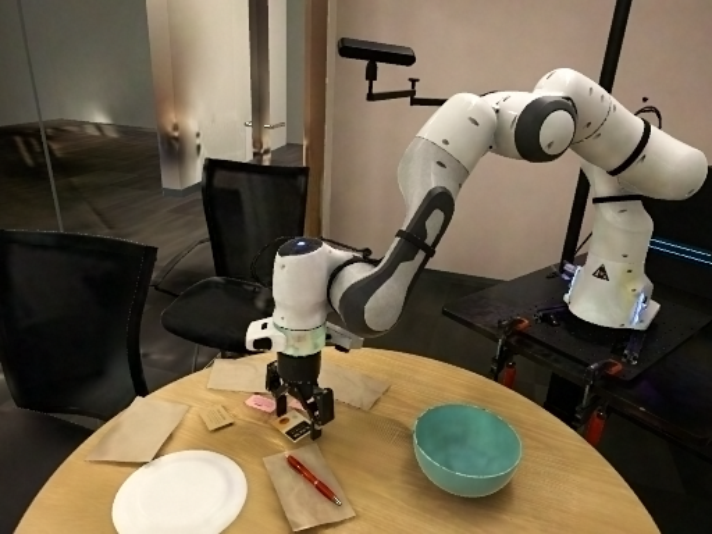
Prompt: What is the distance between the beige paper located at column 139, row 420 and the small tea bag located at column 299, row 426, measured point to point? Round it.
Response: 28 cm

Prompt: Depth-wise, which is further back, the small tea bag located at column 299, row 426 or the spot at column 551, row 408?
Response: the spot at column 551, row 408

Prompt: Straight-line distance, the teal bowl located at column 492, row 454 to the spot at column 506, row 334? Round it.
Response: 32 cm

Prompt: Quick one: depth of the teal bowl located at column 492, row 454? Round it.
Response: 89 cm

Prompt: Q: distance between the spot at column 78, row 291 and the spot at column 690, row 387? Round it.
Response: 135 cm

